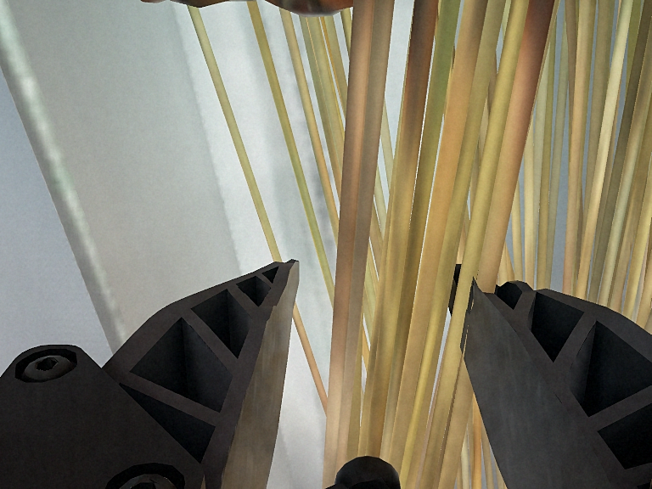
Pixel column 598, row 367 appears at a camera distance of 91mm.
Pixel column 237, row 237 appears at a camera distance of 234mm.
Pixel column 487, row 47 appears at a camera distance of 93mm.
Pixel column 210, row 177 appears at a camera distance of 219mm.
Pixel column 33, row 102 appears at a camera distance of 146mm.
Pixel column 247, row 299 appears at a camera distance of 98mm.
